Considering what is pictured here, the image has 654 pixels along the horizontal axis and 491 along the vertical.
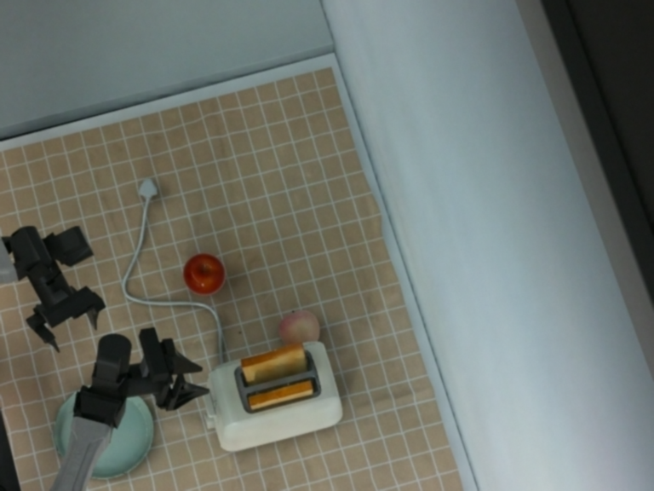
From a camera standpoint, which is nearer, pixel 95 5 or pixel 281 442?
pixel 281 442

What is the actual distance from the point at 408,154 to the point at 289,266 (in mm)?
447

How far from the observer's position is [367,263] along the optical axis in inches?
172.66

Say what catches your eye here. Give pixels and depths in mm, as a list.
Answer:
- white power cord [147,187]: 4395 mm
- red apple [197,268]: 4301 mm
- toasted bread slice [301,389]: 4067 mm

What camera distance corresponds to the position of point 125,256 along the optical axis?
4381 millimetres

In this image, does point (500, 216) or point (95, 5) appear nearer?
point (500, 216)

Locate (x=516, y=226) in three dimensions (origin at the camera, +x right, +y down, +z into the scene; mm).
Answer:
(272, -27, 3309)

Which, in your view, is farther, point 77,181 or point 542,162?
point 77,181

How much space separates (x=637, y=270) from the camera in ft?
8.45

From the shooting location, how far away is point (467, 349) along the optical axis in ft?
13.02

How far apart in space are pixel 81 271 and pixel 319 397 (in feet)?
1.85

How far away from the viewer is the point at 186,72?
4498 millimetres

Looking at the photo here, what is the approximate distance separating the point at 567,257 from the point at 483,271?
0.60m

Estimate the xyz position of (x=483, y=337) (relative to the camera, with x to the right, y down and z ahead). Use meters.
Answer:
(0.257, 0.152, 3.792)

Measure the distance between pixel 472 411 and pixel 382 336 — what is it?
31.8 cm

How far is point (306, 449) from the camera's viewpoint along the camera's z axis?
4.25 metres

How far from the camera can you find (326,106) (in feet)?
14.79

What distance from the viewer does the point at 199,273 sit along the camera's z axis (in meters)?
4.30
